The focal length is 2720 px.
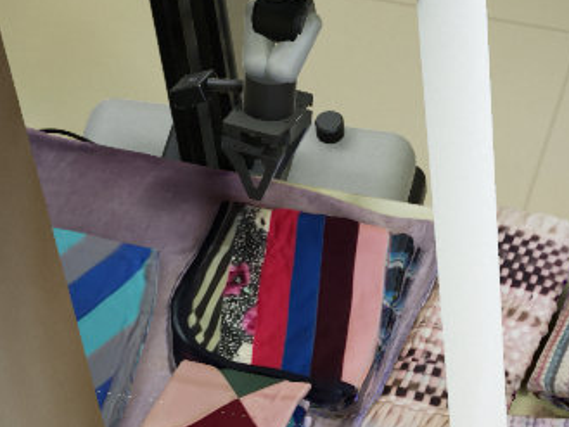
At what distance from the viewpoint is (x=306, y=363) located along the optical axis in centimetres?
285.5

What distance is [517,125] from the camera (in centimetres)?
400.5

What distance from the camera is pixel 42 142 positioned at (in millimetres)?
3108

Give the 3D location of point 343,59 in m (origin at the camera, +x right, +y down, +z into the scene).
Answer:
(0.089, -0.233, 4.114)

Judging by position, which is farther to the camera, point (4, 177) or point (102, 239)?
point (102, 239)

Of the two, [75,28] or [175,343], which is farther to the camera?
[75,28]

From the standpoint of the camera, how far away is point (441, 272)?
1524mm

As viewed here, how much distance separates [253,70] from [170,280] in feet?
0.853

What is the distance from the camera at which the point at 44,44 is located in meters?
4.190

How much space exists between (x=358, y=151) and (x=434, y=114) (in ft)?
7.595

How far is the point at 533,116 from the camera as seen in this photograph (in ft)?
13.163

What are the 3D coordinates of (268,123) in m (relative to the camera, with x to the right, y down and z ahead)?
(-0.017, -0.096, 2.893)

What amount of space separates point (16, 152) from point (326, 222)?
1.330m

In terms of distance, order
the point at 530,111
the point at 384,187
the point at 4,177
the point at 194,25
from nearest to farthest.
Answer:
the point at 4,177 → the point at 194,25 → the point at 384,187 → the point at 530,111

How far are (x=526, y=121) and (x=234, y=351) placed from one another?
1.234m

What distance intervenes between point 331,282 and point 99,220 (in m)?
0.288

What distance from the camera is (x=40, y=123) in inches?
161.10

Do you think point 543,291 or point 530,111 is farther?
point 530,111

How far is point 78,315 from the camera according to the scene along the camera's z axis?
2.937 meters

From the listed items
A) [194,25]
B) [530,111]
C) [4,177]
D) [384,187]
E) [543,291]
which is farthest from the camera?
[530,111]

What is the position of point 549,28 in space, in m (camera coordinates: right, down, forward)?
(0.400, -0.280, 4.114)

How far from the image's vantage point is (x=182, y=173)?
306.0 cm

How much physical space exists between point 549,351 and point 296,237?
1.037 ft
